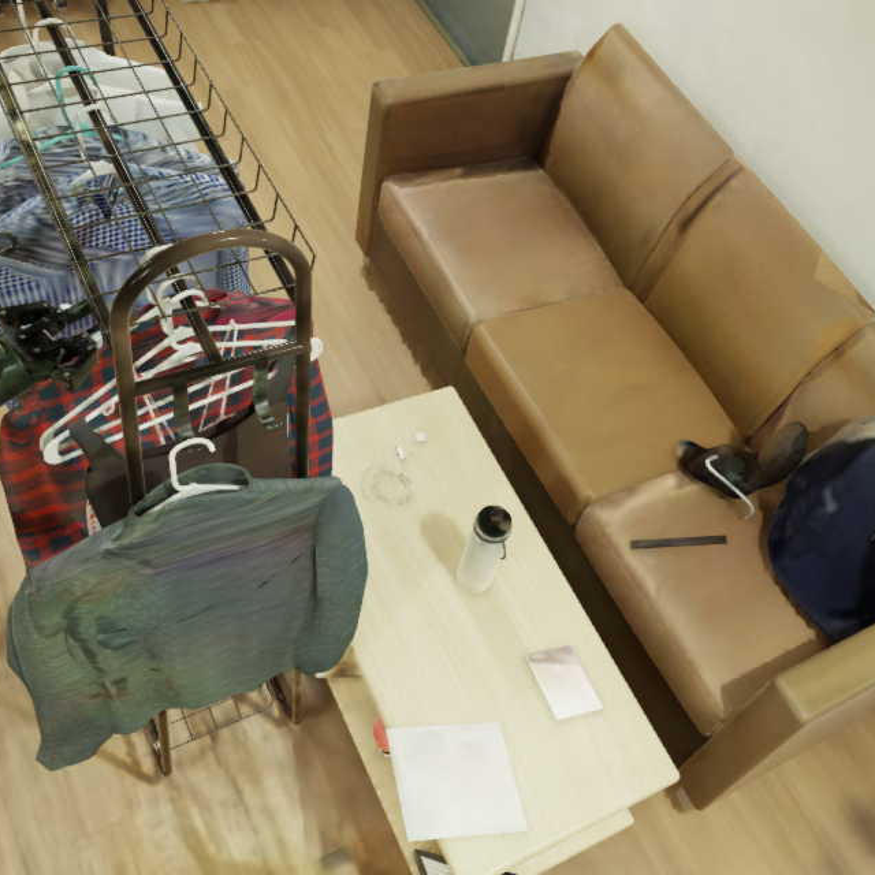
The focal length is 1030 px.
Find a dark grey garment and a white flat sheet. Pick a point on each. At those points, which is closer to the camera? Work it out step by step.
Dark grey garment: at (174, 602), depth ≈ 147.4 cm
White flat sheet: at (439, 793), depth ≈ 194.0 cm
Depths: 147.4 < 194.0
Closer to the camera: dark grey garment
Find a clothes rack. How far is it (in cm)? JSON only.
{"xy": [126, 294], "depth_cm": 103.0}
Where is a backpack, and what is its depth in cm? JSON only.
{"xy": [842, 570], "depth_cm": 224.2}
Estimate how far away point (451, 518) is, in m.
2.30
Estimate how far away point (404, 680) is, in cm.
205.9
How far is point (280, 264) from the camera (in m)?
1.22
